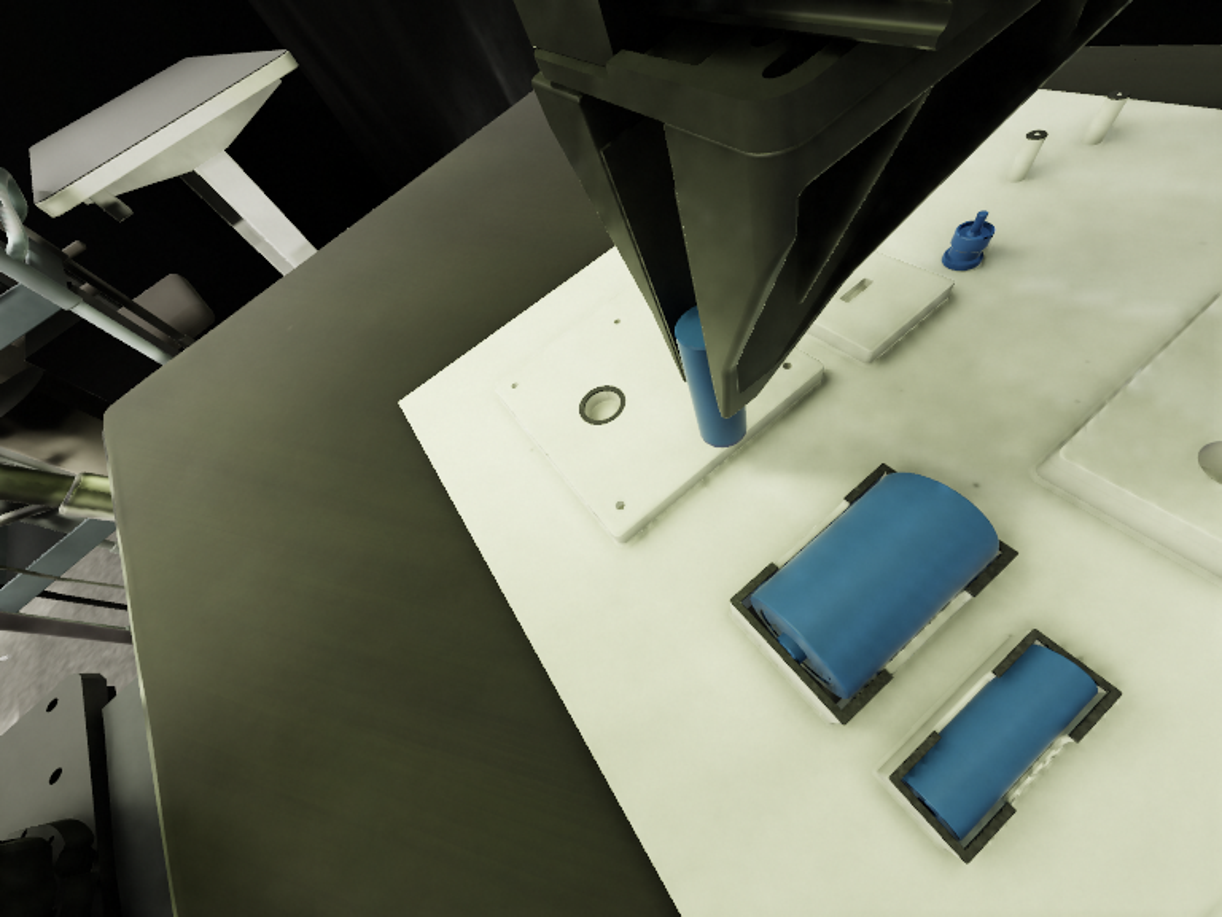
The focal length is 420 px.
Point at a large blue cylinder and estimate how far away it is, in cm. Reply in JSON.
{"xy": [944, 542], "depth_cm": 10.7}
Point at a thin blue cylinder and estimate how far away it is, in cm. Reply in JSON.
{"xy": [952, 788], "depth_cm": 9.7}
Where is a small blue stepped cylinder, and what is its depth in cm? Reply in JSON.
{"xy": [963, 253], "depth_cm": 18.1}
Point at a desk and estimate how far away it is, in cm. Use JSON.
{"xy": [164, 109], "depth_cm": 102.1}
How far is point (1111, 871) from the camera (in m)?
0.095
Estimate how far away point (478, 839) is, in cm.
13.5
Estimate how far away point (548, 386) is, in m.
0.207
